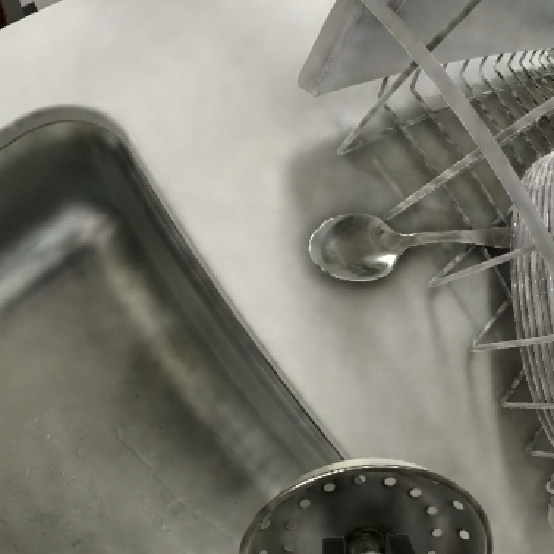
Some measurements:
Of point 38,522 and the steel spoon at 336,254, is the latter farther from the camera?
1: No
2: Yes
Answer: 1
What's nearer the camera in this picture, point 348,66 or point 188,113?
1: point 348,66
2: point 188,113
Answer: 1
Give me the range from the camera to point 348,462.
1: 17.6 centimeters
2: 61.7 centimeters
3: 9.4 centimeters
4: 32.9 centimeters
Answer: 3
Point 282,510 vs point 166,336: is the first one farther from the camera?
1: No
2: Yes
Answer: 1
